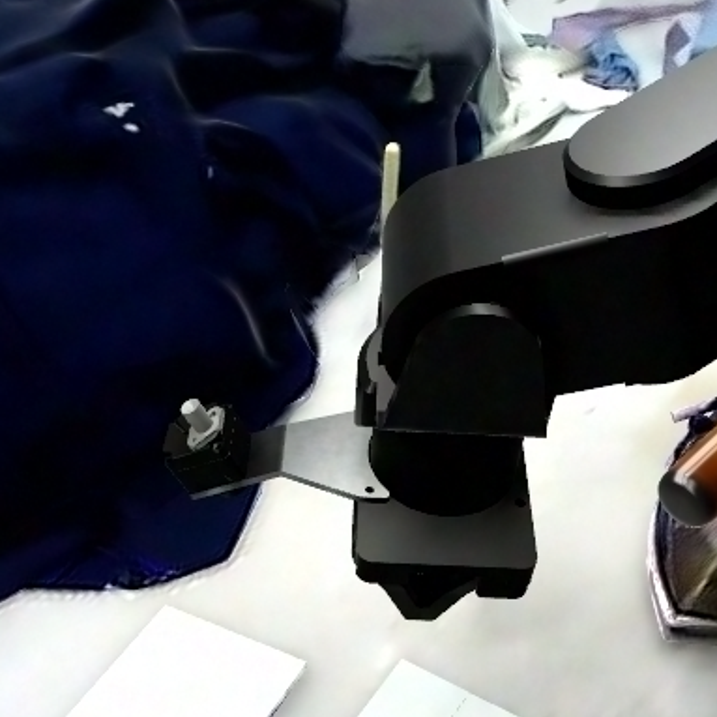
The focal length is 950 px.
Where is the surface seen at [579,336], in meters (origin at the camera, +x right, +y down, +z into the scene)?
(0.067, -0.006, 0.288)

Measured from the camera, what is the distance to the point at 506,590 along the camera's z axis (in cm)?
34.6

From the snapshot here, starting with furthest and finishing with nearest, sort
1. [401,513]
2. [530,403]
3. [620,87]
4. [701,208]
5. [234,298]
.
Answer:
[620,87], [234,298], [401,513], [530,403], [701,208]

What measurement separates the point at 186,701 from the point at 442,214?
0.300 meters

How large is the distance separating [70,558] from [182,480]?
0.810 ft

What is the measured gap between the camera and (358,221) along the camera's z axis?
0.758 metres

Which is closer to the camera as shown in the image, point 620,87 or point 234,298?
point 234,298

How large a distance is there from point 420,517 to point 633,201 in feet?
0.452

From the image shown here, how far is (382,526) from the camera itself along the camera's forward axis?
0.339 meters

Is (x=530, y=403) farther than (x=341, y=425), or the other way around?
(x=341, y=425)

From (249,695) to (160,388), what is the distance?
0.204 meters

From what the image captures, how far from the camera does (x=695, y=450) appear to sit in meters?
0.410

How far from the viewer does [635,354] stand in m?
0.292

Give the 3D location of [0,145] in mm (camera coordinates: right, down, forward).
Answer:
(-216, -127, 604)

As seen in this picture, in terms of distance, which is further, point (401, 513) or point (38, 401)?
point (38, 401)

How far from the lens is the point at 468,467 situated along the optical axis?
328 millimetres

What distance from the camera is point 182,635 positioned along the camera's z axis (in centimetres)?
50.4

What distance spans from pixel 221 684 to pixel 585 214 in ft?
1.044

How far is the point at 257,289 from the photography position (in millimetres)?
663

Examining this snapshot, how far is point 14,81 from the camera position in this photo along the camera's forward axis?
2.180 ft

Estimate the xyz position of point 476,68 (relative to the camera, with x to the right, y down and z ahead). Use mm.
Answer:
(99, -239, 829)

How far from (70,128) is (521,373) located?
42.5 cm

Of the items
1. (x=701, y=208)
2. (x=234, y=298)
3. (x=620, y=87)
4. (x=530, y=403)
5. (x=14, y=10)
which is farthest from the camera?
(x=620, y=87)
